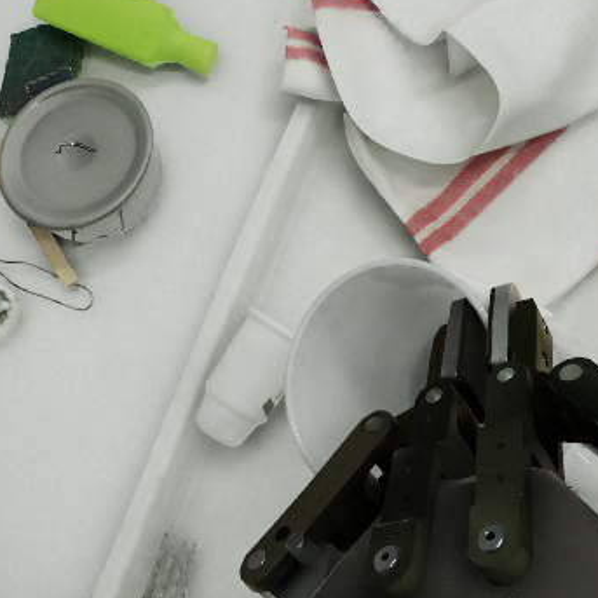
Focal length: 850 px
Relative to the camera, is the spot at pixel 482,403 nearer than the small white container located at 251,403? Yes.
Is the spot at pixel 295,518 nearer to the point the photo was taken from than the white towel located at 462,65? Yes.
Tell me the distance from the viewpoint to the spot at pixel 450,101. 18.6 inches.
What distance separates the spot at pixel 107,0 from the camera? 21.9 inches.
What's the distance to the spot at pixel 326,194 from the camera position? 20.5 inches.
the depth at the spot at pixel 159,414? 20.1 inches.
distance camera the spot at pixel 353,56 18.8 inches.
